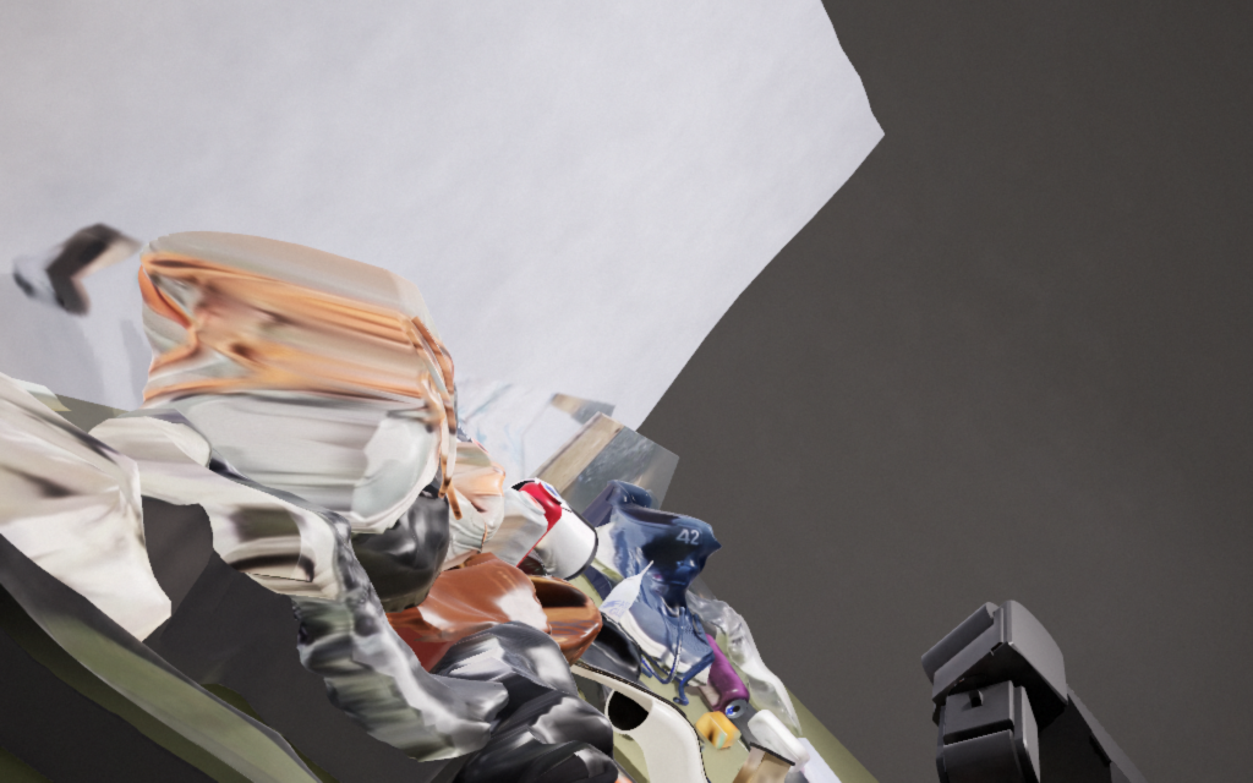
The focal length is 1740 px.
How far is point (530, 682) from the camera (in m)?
1.20
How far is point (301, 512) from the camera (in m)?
1.05
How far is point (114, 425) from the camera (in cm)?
100.2
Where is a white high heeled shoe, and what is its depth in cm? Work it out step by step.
Pixel: (650, 728)
Edge pixels: (626, 733), (670, 702)
Apparent span = sqrt((670 - 626)^2 + (733 - 702)^2) = 54 px
Real span ≈ 4.9 cm
Depth = focal length * real span / apparent span = 1740 * 4.9 / 54 = 157.9 cm
